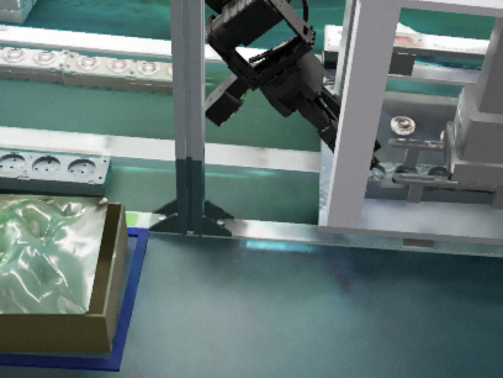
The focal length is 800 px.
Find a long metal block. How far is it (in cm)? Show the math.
Location: (95, 75)
Edge pixels: (64, 67), (169, 77)
Apparent size = sqrt((169 - 64)^2 + (77 - 67)^2) = 105 px
Physical size ≈ 16.0 cm
Distance from the camera = focal length * physical size / apparent size = 800 * 16.0 / 105 = 121.9 cm
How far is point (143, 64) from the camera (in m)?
1.26
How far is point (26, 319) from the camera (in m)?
0.85
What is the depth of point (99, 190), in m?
1.06
